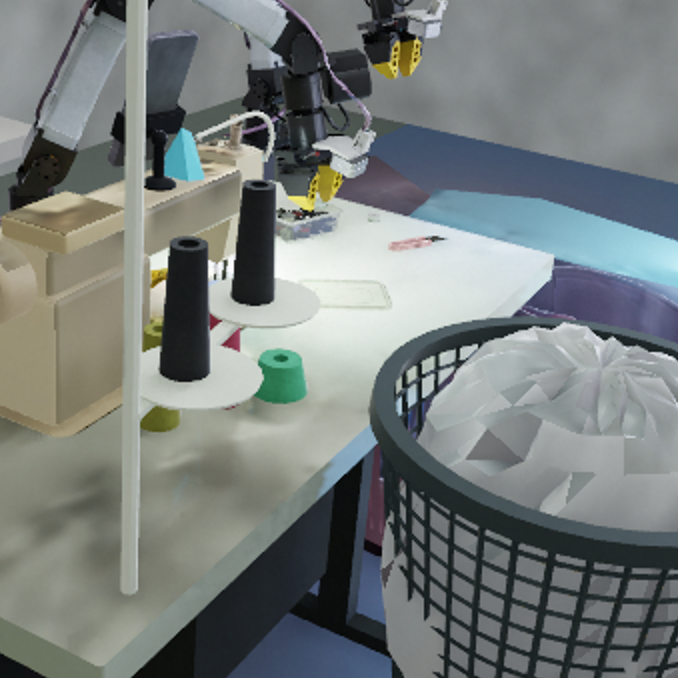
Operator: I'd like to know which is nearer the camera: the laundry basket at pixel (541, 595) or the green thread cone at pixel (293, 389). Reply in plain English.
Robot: Looks like the laundry basket.
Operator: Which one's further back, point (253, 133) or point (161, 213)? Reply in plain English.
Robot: Point (253, 133) lies farther out.
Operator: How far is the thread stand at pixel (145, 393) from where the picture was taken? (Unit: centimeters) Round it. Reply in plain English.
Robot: Its depth is about 94 cm.
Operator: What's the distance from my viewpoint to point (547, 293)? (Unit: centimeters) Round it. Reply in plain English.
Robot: 265 cm, roughly.
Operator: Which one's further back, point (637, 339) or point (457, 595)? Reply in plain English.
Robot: Point (637, 339) is more distant.
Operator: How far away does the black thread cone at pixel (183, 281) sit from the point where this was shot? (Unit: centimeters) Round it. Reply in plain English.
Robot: The black thread cone at pixel (183, 281) sits about 92 cm away.
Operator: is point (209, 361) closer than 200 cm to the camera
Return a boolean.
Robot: True
